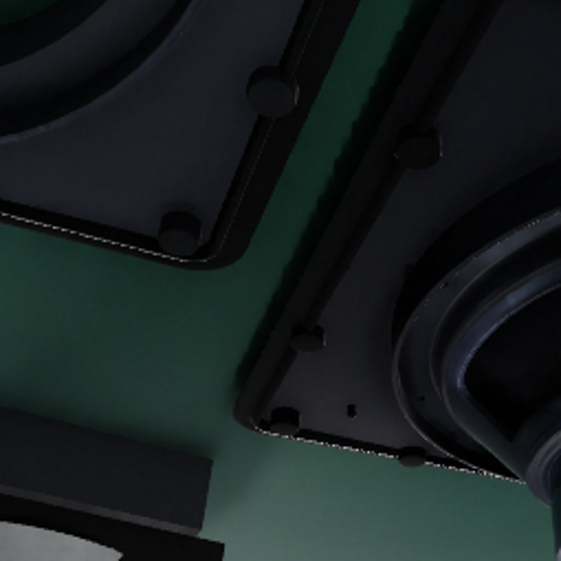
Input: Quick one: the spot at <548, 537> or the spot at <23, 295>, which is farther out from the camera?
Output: The spot at <548, 537>
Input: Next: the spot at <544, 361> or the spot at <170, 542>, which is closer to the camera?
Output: The spot at <544, 361>
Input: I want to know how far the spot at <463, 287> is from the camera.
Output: 28.6 cm
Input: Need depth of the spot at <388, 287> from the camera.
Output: 30.6 cm
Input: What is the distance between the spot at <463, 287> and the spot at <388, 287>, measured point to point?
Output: 3.0 cm
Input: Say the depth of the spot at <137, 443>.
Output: 43.5 cm
